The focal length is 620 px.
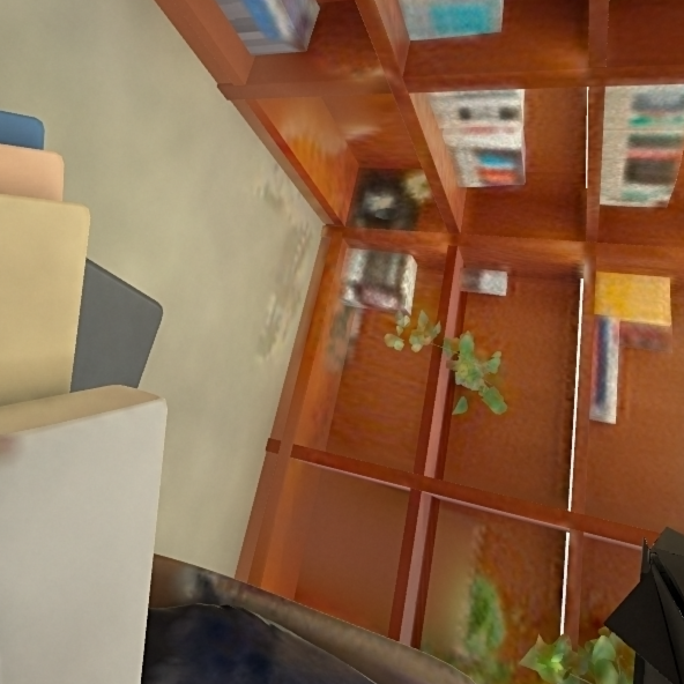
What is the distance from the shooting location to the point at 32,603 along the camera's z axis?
0.517 feet

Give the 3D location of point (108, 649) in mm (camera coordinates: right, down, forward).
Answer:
(-66, 79, 189)

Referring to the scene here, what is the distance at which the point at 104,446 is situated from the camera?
0.552 feet

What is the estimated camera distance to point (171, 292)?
1.54 metres

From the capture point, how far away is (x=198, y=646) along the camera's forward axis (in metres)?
0.73

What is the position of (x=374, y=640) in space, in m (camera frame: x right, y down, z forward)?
(0.030, 0.317, 0.810)

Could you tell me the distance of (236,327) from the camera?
6.132 ft

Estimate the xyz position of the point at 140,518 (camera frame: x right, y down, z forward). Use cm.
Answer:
(-5.9, 4.6, 19.0)

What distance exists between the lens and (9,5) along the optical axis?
95.0 cm

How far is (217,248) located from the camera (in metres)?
1.70

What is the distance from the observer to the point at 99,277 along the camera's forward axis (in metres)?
0.29

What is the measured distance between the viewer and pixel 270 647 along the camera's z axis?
0.74 metres
